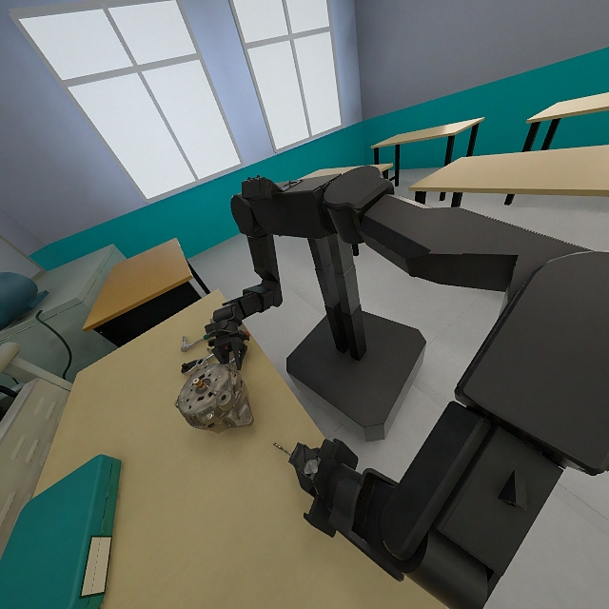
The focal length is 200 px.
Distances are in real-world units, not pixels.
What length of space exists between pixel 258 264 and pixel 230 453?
0.591 meters

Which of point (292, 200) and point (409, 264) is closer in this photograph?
point (409, 264)

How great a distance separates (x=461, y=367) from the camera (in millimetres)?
1143

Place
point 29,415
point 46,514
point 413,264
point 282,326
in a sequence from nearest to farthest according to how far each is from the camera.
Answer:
1. point 413,264
2. point 46,514
3. point 29,415
4. point 282,326

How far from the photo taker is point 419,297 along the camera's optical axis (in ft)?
5.276

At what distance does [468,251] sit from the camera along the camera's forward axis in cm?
24.4

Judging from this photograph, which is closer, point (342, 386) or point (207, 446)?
point (207, 446)

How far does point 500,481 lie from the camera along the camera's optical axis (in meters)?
0.168

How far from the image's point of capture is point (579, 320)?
159mm

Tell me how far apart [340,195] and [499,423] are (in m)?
0.404

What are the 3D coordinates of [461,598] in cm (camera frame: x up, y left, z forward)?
(-23.5, -12.5, 16.3)

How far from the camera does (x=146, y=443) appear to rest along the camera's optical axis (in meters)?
0.516

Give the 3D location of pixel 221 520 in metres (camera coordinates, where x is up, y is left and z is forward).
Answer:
(-0.391, 0.150, 0.367)

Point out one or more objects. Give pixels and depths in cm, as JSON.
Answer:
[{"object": "alternator housing", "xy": [225, 387], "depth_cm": 40.4}, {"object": "grey alternator", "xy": [243, 418], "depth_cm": 44.0}]

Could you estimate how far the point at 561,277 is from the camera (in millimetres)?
174

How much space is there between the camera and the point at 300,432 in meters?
0.439

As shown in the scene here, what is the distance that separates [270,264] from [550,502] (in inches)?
52.69

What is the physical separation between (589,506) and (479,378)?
1173mm
